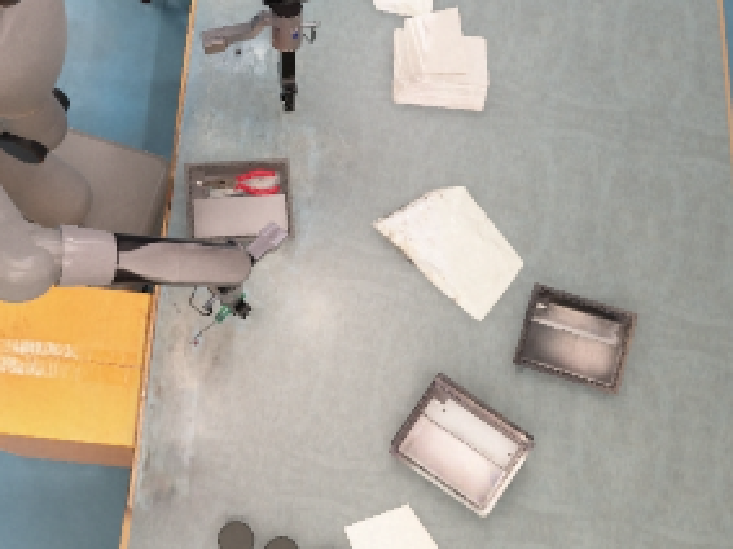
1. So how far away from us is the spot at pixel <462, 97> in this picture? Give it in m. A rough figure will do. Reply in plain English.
I'd say 1.9 metres.
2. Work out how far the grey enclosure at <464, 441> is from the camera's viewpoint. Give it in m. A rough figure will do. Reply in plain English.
I'd say 1.7 metres.
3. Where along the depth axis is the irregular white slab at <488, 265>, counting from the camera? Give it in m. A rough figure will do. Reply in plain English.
The camera is 1.8 metres from the irregular white slab at <488, 265>.
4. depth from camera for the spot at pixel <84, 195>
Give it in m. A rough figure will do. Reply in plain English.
I'd say 2.2 metres.
